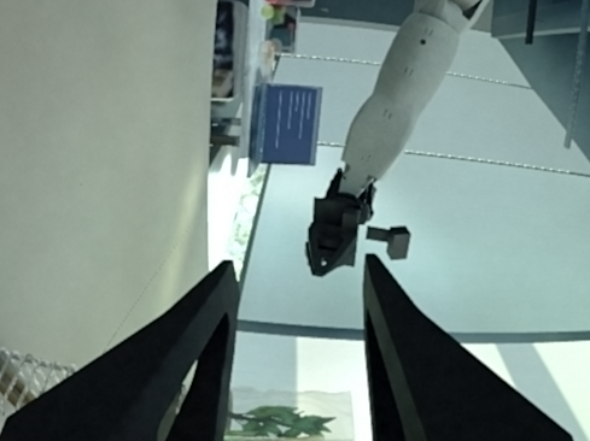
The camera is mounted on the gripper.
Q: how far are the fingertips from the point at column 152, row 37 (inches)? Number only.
17.6
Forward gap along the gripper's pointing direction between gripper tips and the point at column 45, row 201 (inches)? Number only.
5.8
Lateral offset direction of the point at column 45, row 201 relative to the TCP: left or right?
left
